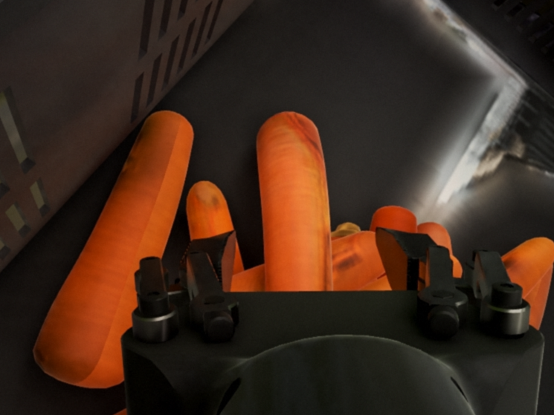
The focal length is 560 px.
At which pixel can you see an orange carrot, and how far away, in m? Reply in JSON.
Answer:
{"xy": [300, 147], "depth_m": 0.290}

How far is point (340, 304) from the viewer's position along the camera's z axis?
13.9 centimetres

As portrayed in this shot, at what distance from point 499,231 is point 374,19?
173 mm

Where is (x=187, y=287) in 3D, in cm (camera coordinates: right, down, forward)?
(-2.7, 2.4, 16.8)

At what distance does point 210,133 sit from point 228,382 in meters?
0.25

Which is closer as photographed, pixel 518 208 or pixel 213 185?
pixel 213 185

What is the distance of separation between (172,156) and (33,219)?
2.85 inches

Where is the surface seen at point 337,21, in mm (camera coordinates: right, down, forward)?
(42, -129, 388)

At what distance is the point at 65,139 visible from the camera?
0.23 m

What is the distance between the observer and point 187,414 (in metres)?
0.11

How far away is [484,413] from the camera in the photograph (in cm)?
10.8

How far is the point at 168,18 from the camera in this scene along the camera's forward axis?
0.778 feet

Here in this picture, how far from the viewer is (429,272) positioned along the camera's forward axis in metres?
0.14

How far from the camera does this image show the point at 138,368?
0.385 ft

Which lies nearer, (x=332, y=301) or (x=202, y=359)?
(x=202, y=359)

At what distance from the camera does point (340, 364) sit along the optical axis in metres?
0.09

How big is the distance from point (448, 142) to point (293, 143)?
0.15m

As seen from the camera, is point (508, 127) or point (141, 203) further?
point (508, 127)
